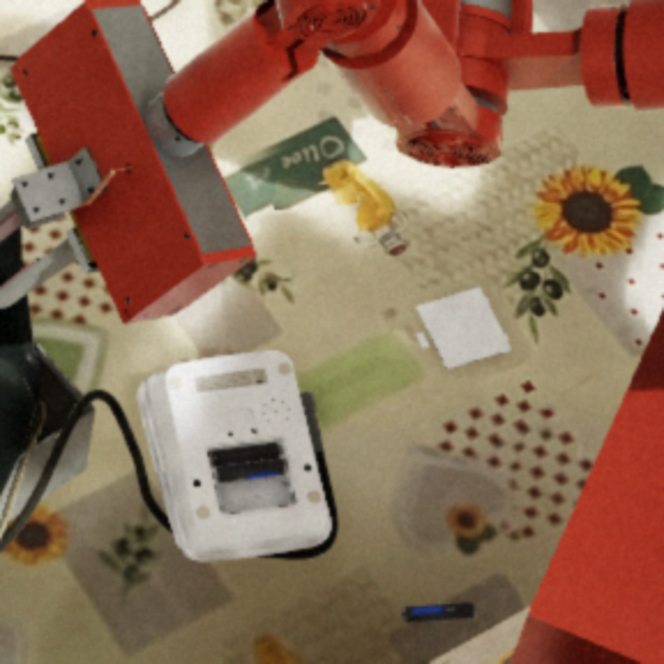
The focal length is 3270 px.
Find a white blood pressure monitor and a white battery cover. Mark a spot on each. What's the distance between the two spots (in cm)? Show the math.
White blood pressure monitor: at (263, 409), depth ≈ 198.7 cm
White battery cover: at (448, 328), depth ≈ 207.5 cm
Difference across the image ≈ 13.1 cm
Depth difference = 207.5 - 198.7 = 8.8 cm
Total distance = √(difference across the image² + depth difference²) = √(13.1² + 8.8²) = 15.8 cm
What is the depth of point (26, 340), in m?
1.97
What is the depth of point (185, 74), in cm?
174.0
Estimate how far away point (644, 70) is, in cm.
186.8
